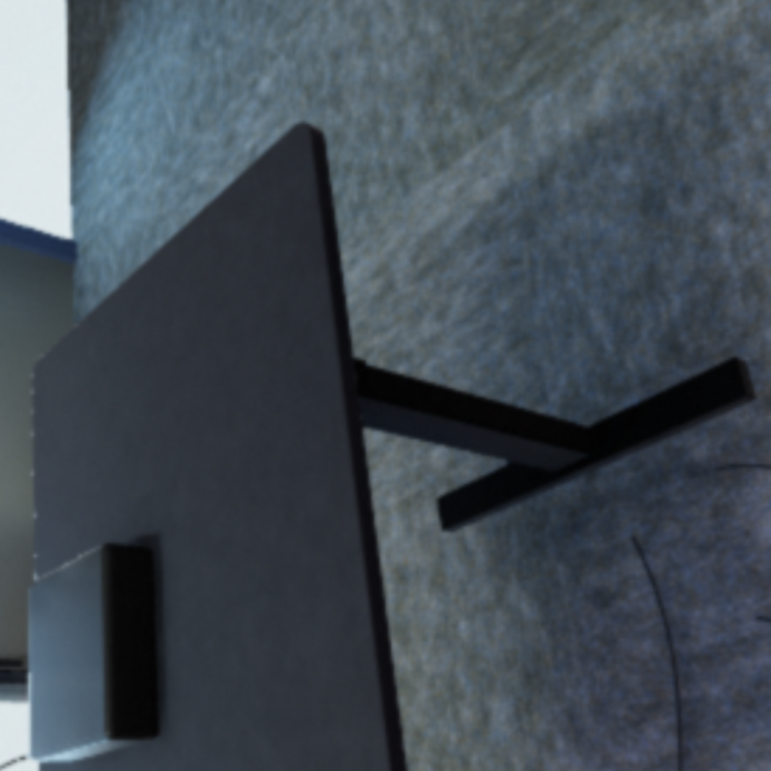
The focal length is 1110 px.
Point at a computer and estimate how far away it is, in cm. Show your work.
Pixel: (102, 620)
Edges: (94, 549), (94, 753)
Size in pixels = 753 - 549 = 204 px
Real size ~ 20.7 cm
Depth = focal length * real size / size in pixels = 1110 * 20.7 / 204 = 112.6 cm
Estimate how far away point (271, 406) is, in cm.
105.7
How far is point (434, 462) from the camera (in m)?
2.082
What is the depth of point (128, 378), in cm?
128.0
